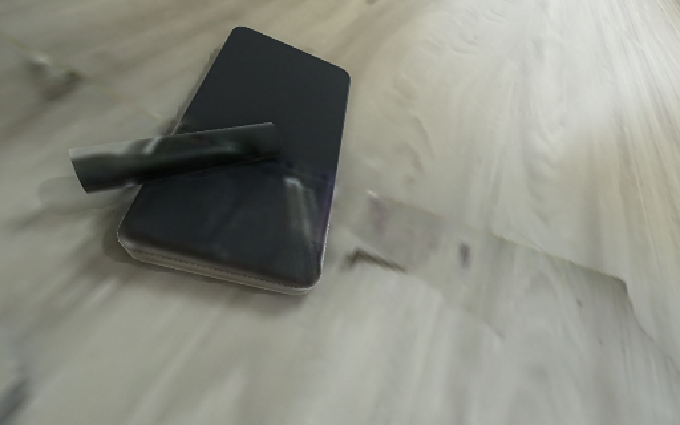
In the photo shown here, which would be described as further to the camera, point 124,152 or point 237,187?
point 237,187

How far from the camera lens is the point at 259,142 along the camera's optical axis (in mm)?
115

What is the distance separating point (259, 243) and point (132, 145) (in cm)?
5.3

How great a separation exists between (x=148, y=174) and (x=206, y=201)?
20mm

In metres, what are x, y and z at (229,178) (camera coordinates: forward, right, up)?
(0.115, -0.045, 0.014)

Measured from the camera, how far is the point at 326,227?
121 millimetres

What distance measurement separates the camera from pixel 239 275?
0.101 m

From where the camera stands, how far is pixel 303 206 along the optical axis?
0.399ft

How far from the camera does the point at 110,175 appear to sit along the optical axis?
0.294 ft

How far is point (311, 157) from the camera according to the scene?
135 millimetres

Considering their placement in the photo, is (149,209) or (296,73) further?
(296,73)

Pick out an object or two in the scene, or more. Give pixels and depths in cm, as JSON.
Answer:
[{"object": "black slab", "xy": [245, 202], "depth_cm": 11.3}]

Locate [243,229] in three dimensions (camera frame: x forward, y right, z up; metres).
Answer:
(0.108, -0.037, -0.006)

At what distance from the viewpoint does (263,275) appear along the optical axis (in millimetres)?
103

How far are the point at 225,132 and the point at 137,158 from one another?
0.031 m

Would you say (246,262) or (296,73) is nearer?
(246,262)

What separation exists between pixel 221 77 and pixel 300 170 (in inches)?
2.40

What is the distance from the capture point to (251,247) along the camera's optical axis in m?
0.106
